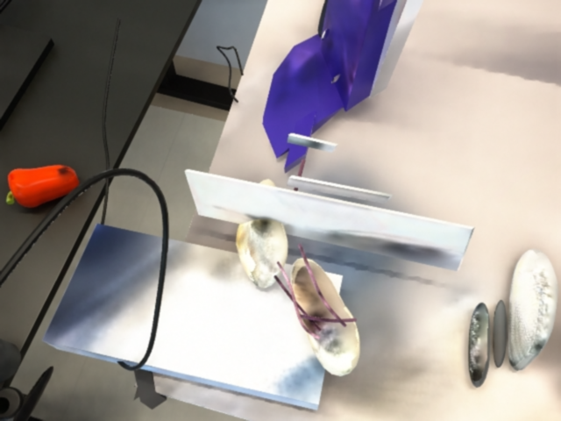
depth gap the red pepper toy near (33,190) vs the spot at pixel (462,228): 0.209 metres
the red pepper toy near (33,190)–the spot at pixel (462,228) distance: 0.468 metres
camera proximity the spot at pixel (227,312) vs the spot at pixel (249,147): The spot at pixel (227,312)
